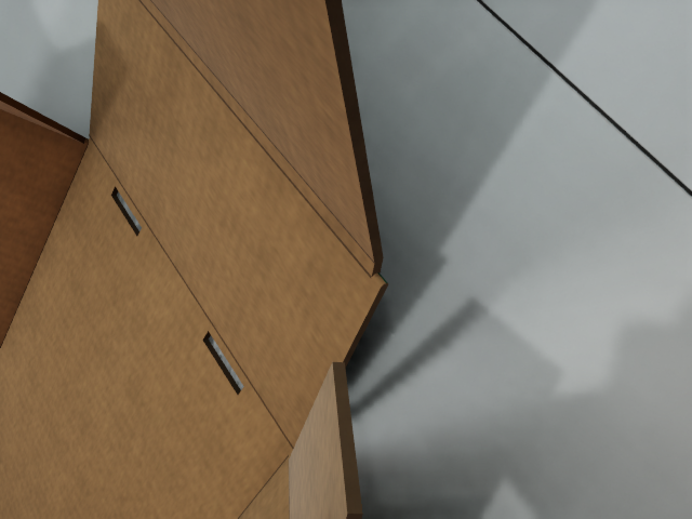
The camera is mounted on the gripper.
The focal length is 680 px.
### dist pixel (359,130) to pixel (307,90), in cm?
Best guess: 1.4 centimetres.

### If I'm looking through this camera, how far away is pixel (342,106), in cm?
Estimated at 11.1 centimetres.

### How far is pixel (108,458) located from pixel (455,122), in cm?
It's about 20.0 centimetres.

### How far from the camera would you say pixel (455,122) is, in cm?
17.4 centimetres or so.

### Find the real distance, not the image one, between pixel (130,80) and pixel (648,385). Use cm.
About 19.2 centimetres.

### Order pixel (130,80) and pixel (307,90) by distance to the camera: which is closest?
pixel (307,90)

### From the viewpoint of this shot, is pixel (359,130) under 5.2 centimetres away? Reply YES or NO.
NO.

